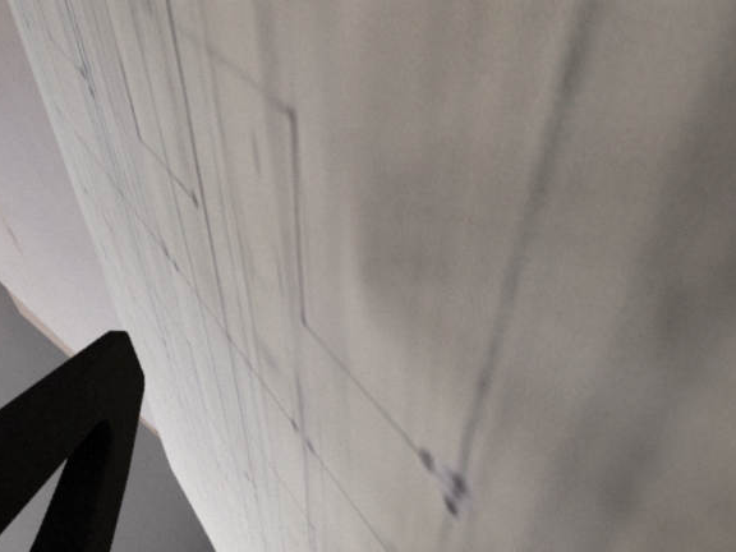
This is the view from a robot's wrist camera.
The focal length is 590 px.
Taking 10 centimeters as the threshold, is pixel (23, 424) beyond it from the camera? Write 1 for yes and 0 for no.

0

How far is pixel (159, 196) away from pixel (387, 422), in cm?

11.4

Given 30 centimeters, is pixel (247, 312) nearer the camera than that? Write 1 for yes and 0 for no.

1

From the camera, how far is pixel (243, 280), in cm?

14.3

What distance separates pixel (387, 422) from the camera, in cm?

10.4

